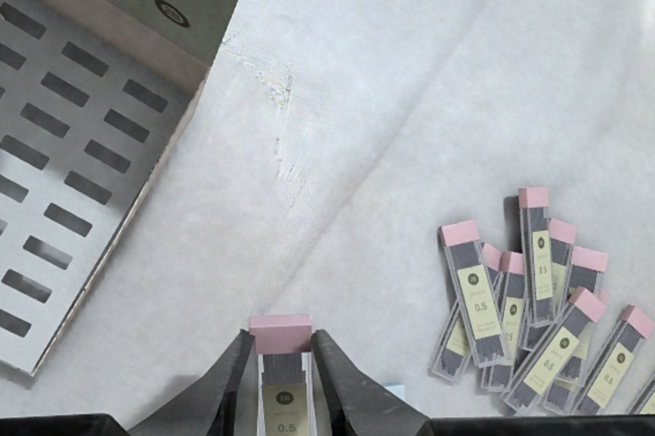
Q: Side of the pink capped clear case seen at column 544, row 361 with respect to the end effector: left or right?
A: Right.
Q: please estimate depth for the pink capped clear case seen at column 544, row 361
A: 25.1 centimeters.
